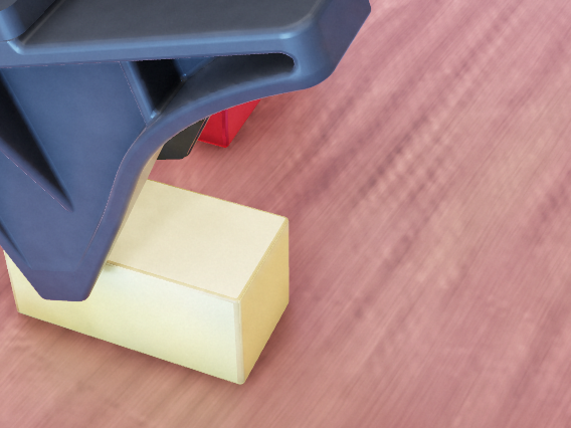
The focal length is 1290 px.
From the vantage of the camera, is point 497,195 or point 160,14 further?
point 497,195

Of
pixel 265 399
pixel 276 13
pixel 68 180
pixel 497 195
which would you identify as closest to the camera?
pixel 276 13

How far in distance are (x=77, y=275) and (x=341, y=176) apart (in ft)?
0.337

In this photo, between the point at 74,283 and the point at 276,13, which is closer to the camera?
the point at 276,13

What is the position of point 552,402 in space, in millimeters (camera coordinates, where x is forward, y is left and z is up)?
(294, -61, -43)

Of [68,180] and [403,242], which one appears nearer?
[68,180]

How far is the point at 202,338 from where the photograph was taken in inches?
11.47

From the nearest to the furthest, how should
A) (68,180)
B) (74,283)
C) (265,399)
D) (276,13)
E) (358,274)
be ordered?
(276,13) < (68,180) < (74,283) < (265,399) < (358,274)

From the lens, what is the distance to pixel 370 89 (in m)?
0.379

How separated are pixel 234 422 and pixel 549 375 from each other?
0.074 metres

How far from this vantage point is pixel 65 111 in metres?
0.234

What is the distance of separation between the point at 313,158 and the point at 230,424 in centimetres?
9.4

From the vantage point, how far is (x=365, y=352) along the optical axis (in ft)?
1.001

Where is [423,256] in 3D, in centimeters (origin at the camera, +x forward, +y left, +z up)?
(32.8, -3.5, -1.1)

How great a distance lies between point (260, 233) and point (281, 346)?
3.0 cm

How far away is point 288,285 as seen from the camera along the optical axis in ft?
1.021

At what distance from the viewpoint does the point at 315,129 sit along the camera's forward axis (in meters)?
0.366

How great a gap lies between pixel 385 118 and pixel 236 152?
0.045 meters

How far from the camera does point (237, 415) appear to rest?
0.957 ft

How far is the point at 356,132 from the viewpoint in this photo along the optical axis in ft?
1.196

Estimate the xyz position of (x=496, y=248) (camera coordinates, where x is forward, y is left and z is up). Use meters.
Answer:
(0.330, -0.054, -0.009)

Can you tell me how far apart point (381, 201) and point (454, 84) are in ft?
0.184

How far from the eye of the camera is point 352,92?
1.239 feet
